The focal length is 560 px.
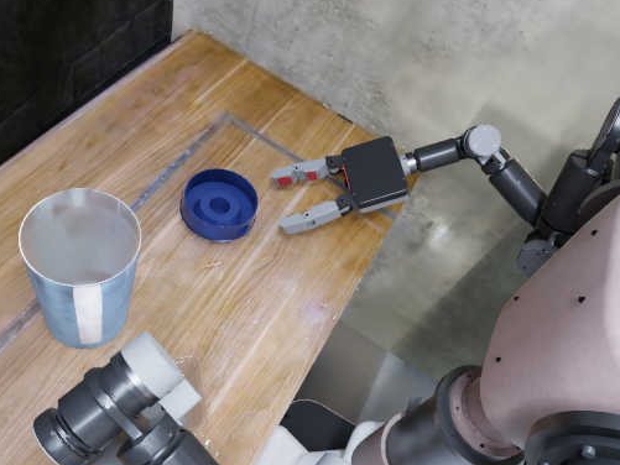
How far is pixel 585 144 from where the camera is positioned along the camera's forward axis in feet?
4.037

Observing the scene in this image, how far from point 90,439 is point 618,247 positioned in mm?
527

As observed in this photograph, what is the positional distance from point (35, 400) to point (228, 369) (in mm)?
315

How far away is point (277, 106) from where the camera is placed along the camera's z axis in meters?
1.439

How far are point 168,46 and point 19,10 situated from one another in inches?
20.09

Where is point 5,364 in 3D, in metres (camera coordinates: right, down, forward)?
(-0.496, 0.215, 0.912)

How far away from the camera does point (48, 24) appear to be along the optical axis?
1.061 m

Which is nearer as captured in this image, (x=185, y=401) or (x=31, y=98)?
(x=185, y=401)

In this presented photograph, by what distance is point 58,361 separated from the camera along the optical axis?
36.90 inches

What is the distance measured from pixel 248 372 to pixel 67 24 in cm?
77.7

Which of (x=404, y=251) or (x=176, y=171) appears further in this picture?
(x=404, y=251)

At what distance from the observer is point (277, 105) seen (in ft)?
4.729

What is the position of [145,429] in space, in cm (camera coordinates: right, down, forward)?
(-14.7, 17.7, 50.0)

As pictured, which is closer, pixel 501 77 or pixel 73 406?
pixel 73 406

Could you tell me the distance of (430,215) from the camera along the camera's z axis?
5.173 ft

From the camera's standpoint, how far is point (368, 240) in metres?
1.275

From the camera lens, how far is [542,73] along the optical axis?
117.5cm
